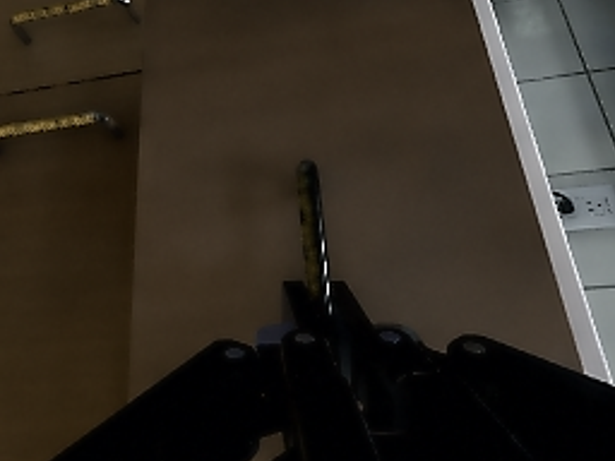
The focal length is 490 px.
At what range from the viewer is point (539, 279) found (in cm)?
18.8

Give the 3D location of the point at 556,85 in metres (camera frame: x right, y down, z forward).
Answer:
(0.441, -0.283, 1.023)

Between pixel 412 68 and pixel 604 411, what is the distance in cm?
15.2

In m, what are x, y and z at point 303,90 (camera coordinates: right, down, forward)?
(-0.006, -0.063, 0.218)

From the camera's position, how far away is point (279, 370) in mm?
122

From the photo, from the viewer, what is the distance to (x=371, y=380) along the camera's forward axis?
131mm

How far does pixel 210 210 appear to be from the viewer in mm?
201

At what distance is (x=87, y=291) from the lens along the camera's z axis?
0.307m

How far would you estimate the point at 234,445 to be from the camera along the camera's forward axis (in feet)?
0.391

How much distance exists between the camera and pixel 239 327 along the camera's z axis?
185 millimetres

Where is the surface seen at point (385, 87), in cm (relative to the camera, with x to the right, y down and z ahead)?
(2.8, -6.2, 21.6)

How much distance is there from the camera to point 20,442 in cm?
27.8

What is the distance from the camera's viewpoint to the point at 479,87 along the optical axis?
21.4cm
